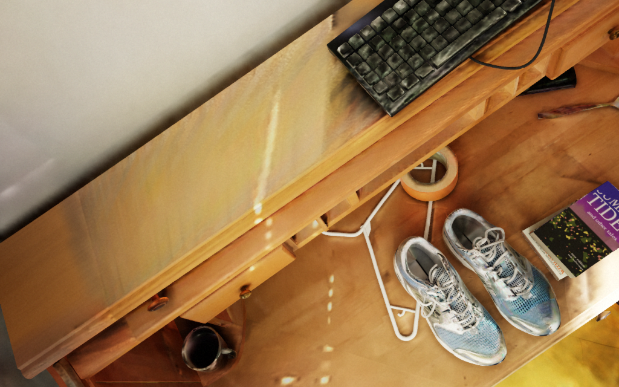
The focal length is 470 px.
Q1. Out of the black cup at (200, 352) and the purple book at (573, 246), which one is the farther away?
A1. The black cup, it's more distant.

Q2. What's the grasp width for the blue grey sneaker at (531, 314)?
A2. My estimate is 8.7 centimetres.

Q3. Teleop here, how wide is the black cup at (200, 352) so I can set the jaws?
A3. Something like 10.1 centimetres.

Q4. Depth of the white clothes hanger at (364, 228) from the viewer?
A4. About 97.2 centimetres.

